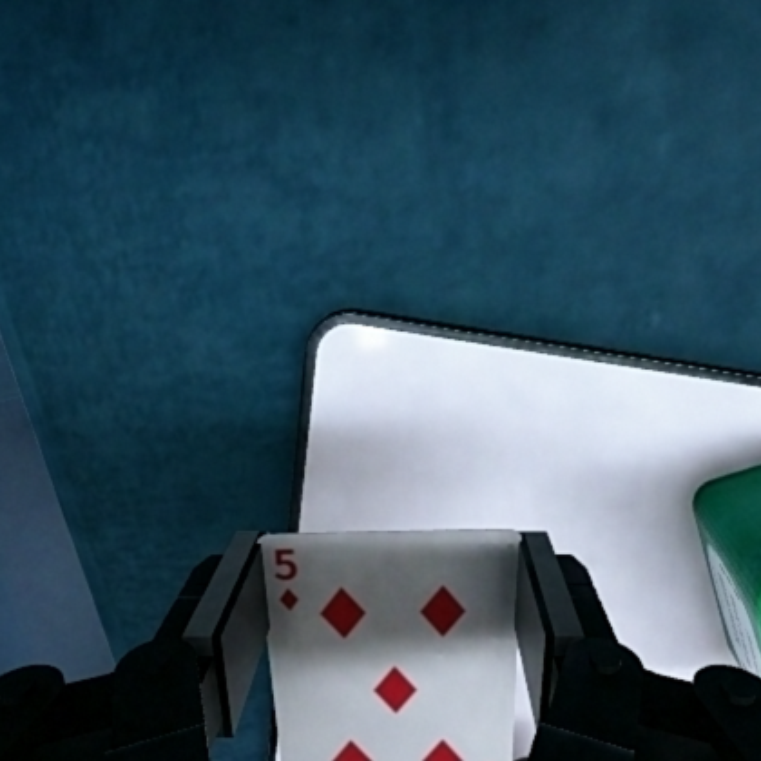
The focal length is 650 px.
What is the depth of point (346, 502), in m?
0.217
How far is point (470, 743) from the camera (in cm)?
15.7
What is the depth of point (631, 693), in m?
0.097
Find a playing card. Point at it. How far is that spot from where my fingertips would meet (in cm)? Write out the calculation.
Where the fingertips would meet: pixel (391, 576), depth: about 14.5 cm
Playing card: pixel (365, 636), depth: about 14.7 cm
Ahead = object depth - fingertip depth = 14.7 - 14.5 = 0.2 cm
Right of the fingertips: about -0.6 cm
Down from the fingertips: about 1.4 cm
Distance = sqrt(ahead^2 + right^2 + down^2) = sqrt(0.2^2 + (-0.6)^2 + 1.4^2) = 1.5 cm
